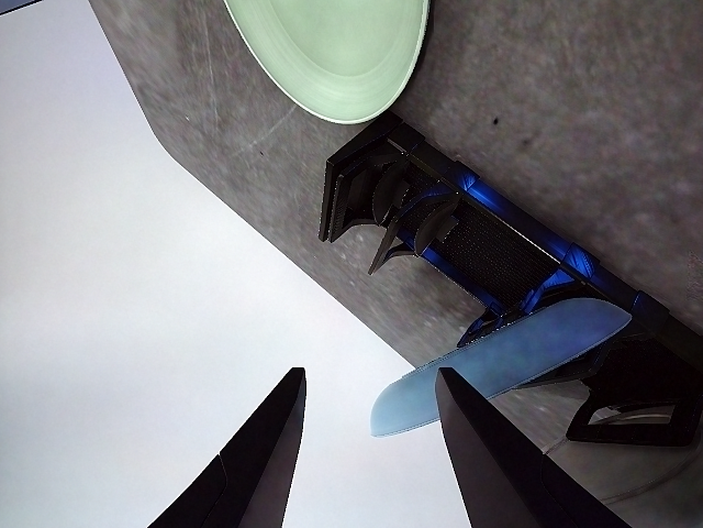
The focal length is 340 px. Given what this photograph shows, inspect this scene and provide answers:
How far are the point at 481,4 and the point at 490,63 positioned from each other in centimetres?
3.1

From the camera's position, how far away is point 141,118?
829 mm

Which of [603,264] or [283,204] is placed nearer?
[603,264]

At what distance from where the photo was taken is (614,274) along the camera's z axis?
0.817ft

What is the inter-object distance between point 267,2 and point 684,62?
283mm

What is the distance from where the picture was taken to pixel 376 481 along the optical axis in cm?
58.7

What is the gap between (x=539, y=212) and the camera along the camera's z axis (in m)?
0.255

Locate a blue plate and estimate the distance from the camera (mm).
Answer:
[553, 325], 186 mm

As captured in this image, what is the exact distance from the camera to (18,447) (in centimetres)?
53.6

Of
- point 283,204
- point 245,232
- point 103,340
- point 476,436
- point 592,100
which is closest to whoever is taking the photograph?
point 476,436

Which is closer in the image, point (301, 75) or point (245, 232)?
point (301, 75)

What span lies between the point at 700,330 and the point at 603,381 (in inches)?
4.17

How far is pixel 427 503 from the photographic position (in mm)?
585

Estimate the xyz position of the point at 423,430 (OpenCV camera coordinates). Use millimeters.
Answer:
(132, 306, 632)

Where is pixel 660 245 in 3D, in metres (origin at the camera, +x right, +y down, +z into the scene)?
(0.193, -0.011, 0.215)

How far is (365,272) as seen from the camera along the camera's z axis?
1.722ft

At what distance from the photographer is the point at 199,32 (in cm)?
38.5

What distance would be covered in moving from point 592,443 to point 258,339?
53.2 centimetres
